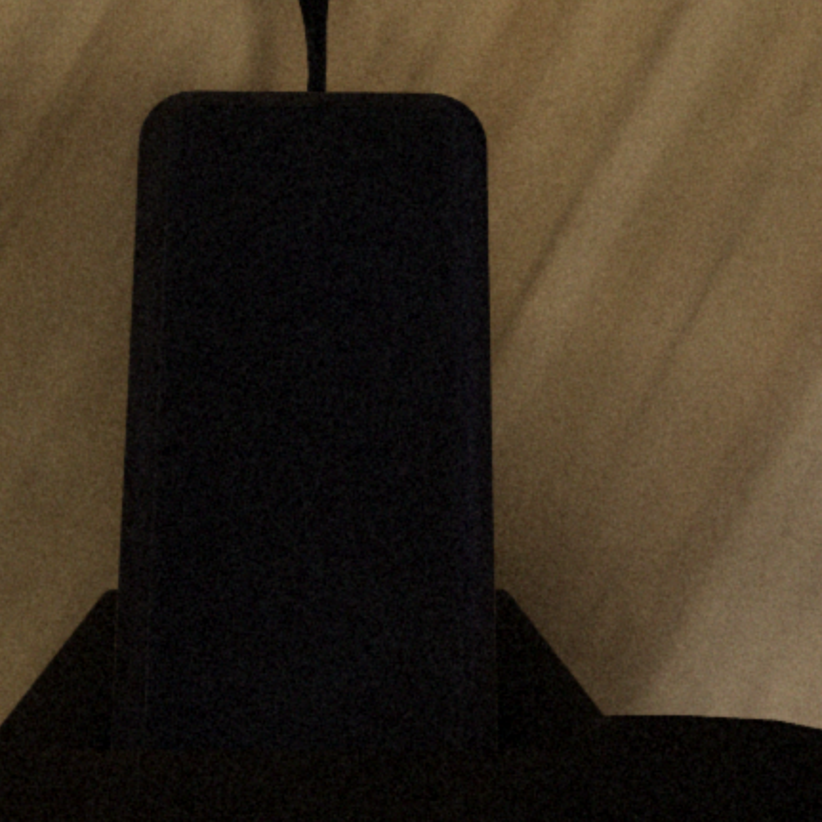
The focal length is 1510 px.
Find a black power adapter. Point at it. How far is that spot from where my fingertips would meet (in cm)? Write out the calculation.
Where the fingertips would meet: at (286, 626), depth: about 15.4 cm
Black power adapter: at (367, 363), depth: about 12.2 cm
Ahead = object depth - fingertip depth = 12.2 - 15.4 = -3.2 cm
Right of the fingertips: about 0.7 cm
Down from the fingertips: about -2.7 cm
Straight-line distance = sqrt(ahead^2 + right^2 + down^2) = sqrt((-3.2)^2 + 0.7^2 + (-2.7)^2) = 4.2 cm
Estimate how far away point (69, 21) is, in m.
0.190
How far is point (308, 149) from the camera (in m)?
0.126
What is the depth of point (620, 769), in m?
0.039
